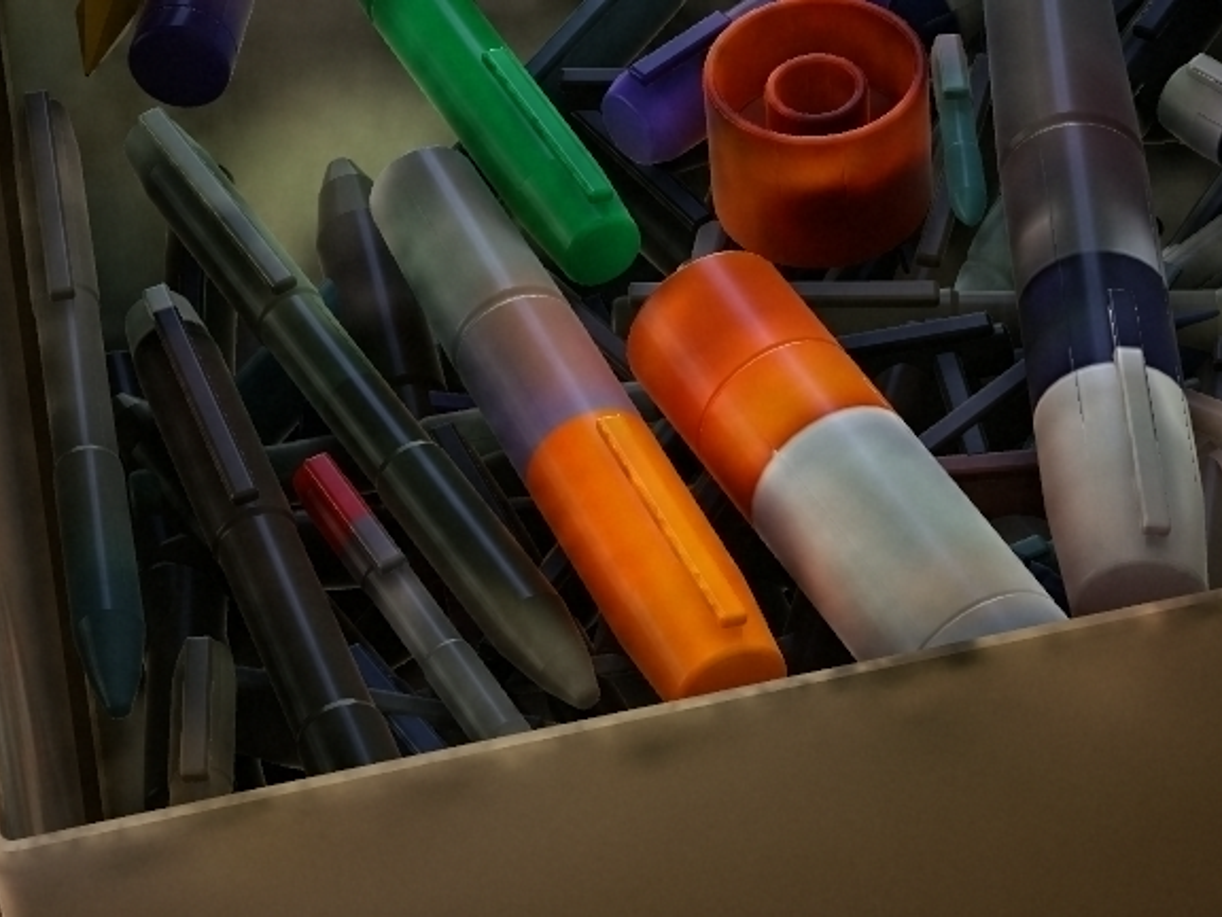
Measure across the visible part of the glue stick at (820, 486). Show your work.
Physical size: about 2.0 cm
Opposite edges: (761, 536), (901, 420)
Size in pixels = sqrt((901 - 761)^2 + (536 - 420)^2) = 182 px
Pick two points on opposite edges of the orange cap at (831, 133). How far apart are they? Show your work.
Physical size: about 2.6 cm
Opposite edges: (706, 133), (930, 133)
Size in pixels = 930 - 706 = 224 px
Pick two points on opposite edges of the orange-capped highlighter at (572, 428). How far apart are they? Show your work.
Physical size: about 1.5 cm
Opposite edges: (513, 464), (627, 395)
Size in pixels = sqrt((627 - 513)^2 + (464 - 395)^2) = 133 px
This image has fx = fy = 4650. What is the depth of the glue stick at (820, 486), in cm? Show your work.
Depth = focal length * physical size / size in pixels = 4650 * 2.0 / 182 = 51.1 cm
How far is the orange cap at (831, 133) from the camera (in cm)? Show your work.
Depth = focal length * physical size / size in pixels = 4650 * 2.6 / 224 = 54.0 cm
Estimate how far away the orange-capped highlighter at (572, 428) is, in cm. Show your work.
Depth = focal length * physical size / size in pixels = 4650 * 1.5 / 133 = 52.4 cm
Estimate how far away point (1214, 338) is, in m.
0.535
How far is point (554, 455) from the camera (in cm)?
50.7
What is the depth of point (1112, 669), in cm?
41.4
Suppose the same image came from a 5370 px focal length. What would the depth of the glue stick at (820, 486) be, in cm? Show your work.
Depth = focal length * physical size / size in pixels = 5370 * 2.0 / 182 = 59.0 cm
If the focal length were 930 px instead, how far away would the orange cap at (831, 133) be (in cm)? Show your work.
Depth = focal length * physical size / size in pixels = 930 * 2.6 / 224 = 10.8 cm
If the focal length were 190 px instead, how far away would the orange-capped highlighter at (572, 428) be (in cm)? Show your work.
Depth = focal length * physical size / size in pixels = 190 * 1.5 / 133 = 2.1 cm
